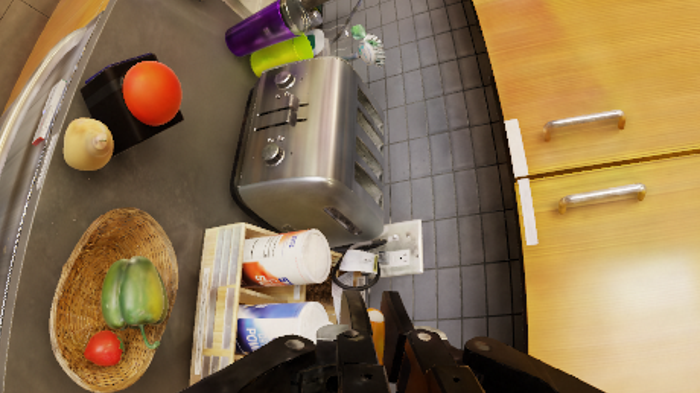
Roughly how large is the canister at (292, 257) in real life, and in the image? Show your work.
Actual size ≈ 12.7 cm
Edges: (243, 261), (330, 255)
Size in the image = √((330 − 243)² + (261 − 255)²) = 87 px
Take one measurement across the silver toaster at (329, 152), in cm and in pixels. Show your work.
Actual size ≈ 29.0 cm
Edges: (235, 152), (384, 152)
Size in the image = 384 − 235 = 149 px
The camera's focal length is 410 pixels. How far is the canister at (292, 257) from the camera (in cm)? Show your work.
Distance = focal length × actual size ÷ size in the image = 410 × 12.7 ÷ 87 = 59.9 cm
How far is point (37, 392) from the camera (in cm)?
38.5
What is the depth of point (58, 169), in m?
0.452
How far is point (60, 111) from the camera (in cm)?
48.6
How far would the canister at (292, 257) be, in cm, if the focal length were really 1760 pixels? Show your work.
Distance = focal length × actual size ÷ size in the image = 1760 × 12.7 ÷ 87 = 256.9 cm
